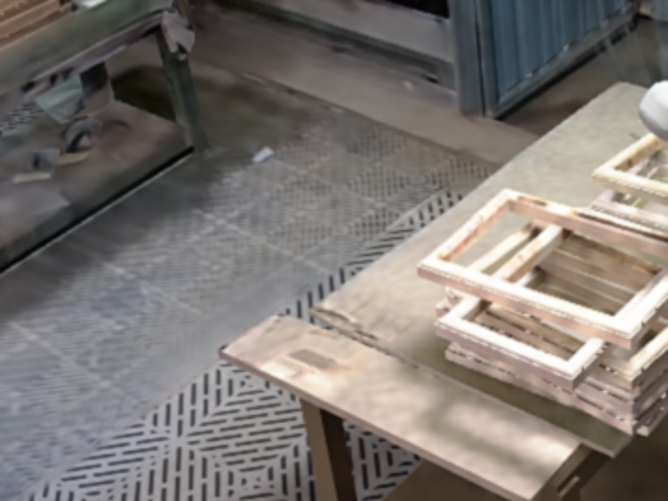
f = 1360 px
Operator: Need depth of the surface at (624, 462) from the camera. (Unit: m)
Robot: 3.34 metres
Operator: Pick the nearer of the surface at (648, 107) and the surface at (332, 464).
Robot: the surface at (648, 107)
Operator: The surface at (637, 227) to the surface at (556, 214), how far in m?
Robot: 0.18 metres
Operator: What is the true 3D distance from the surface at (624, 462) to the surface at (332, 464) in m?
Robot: 0.78 metres
